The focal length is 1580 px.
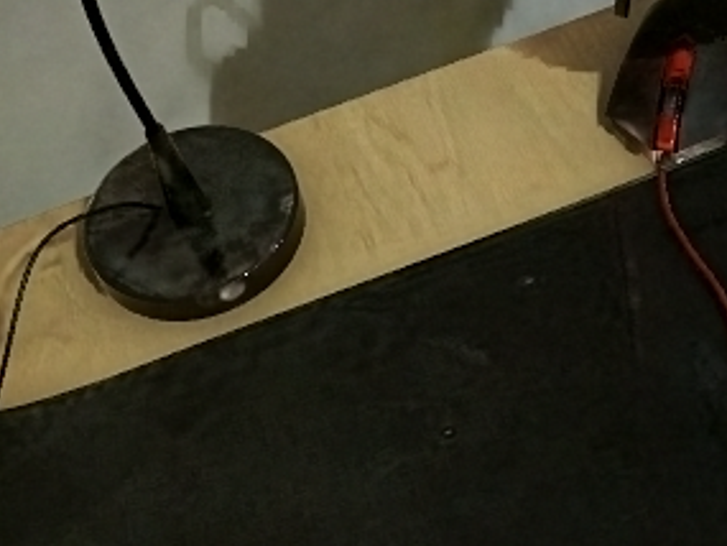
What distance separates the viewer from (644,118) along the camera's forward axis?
0.818 m

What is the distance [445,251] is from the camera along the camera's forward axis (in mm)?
818

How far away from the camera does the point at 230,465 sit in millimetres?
762

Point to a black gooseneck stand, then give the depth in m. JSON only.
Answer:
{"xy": [243, 223], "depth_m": 0.827}

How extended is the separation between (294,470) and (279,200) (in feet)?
0.505

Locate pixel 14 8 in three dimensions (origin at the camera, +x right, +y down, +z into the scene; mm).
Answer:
(-266, -201, 1189)

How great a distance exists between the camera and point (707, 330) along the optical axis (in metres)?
0.756

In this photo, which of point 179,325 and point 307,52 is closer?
point 179,325

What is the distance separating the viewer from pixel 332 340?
794 mm

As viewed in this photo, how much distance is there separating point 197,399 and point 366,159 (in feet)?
0.555

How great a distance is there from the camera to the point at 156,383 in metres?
0.798

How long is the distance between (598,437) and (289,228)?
197mm

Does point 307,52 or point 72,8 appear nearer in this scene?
point 72,8

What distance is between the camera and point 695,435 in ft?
2.378

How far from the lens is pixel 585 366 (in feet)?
2.484

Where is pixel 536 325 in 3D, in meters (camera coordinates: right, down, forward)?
(0.085, 0.025, 0.776)

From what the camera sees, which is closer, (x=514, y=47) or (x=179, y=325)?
(x=179, y=325)

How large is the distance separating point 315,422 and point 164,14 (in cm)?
56.1
